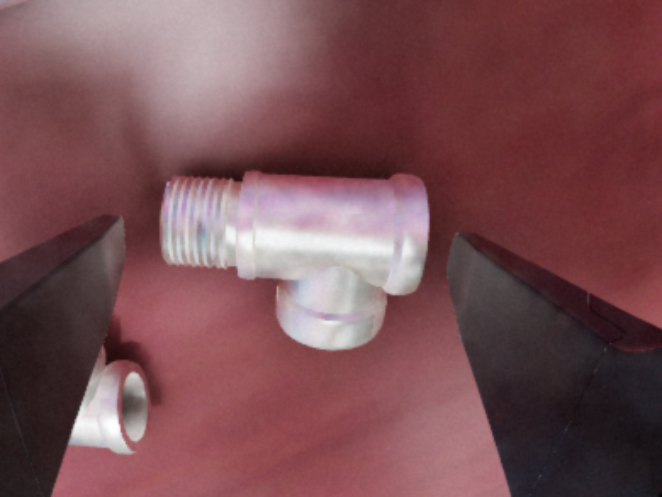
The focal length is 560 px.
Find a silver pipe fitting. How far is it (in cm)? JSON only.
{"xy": [328, 246], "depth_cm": 10.8}
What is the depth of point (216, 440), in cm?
16.9
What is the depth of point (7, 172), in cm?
12.5
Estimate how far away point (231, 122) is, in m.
0.12
